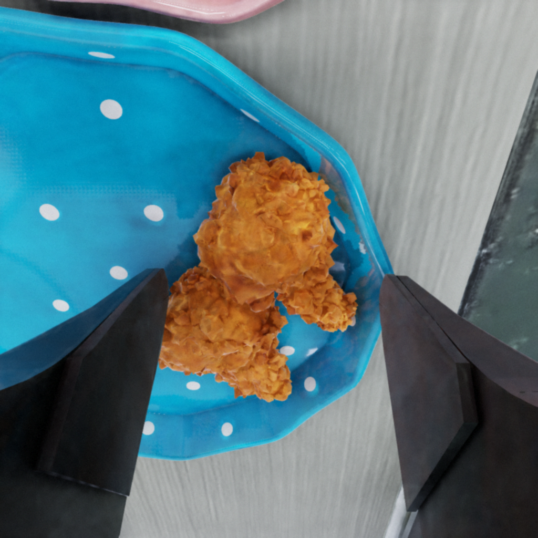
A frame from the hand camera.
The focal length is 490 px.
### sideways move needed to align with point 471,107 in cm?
5.8 to the right

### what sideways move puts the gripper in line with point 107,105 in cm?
5.3 to the left

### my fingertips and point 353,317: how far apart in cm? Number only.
5.1

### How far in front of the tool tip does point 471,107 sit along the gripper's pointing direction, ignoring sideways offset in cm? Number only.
4.7

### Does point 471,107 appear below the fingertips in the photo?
no

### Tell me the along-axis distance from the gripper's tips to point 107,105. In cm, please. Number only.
4.0

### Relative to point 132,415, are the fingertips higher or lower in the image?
higher

